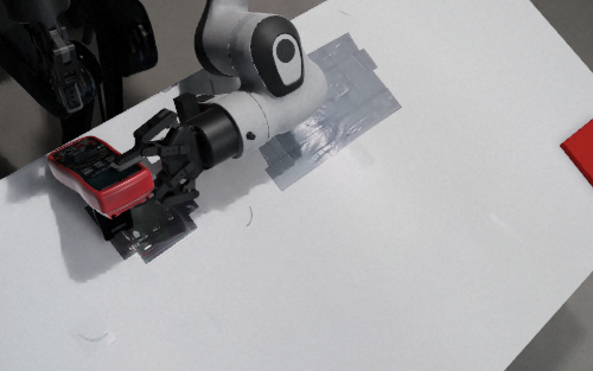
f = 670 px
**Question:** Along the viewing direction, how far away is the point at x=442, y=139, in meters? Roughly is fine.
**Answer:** Depth: 1.2 meters.

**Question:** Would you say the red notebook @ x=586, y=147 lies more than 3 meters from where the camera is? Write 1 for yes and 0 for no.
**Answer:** 0

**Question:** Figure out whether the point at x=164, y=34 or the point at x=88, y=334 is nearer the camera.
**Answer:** It's the point at x=88, y=334.

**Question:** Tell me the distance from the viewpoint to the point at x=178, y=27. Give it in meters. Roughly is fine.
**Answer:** It's about 1.9 meters away.

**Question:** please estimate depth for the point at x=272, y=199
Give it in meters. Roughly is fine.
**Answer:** That's 1.1 meters.

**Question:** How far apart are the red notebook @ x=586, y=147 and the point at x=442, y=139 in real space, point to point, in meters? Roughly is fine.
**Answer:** Looks like 0.3 meters.

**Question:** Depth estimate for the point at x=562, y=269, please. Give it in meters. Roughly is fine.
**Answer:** The point at x=562, y=269 sits about 1.2 meters away.

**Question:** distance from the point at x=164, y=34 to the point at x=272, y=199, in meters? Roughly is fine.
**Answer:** Close to 1.0 meters.

